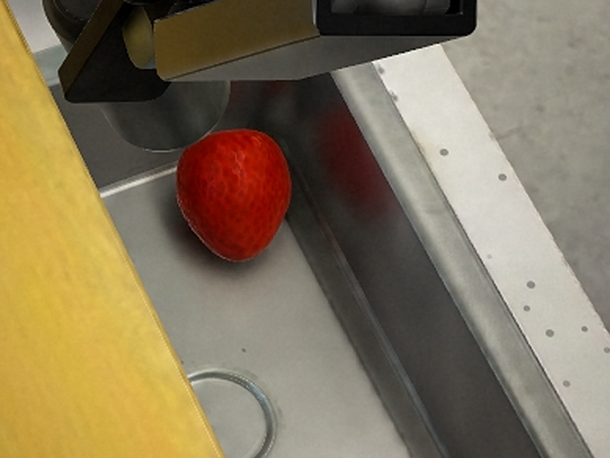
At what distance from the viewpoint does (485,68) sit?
4.810ft

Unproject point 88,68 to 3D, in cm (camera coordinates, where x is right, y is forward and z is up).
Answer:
(-4.2, 43.9, 3.1)

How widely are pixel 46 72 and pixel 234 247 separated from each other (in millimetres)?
92

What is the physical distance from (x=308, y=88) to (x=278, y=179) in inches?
1.35

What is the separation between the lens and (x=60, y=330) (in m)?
0.266

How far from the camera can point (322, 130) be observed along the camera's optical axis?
0.810m

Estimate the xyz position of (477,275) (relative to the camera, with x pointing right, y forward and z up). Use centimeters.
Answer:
(5.7, 75.2, -1.5)

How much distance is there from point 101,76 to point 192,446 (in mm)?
193

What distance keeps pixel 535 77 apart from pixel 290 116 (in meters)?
0.652

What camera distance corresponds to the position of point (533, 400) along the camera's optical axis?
2.395 feet

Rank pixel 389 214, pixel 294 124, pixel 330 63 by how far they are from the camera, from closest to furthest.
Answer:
pixel 330 63, pixel 389 214, pixel 294 124

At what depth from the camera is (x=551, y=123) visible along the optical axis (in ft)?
4.753

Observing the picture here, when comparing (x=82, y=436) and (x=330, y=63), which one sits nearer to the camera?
(x=82, y=436)

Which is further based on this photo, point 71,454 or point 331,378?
point 331,378

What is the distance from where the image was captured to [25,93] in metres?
0.281

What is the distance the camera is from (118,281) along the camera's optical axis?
0.884ft

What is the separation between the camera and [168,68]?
40.2 centimetres
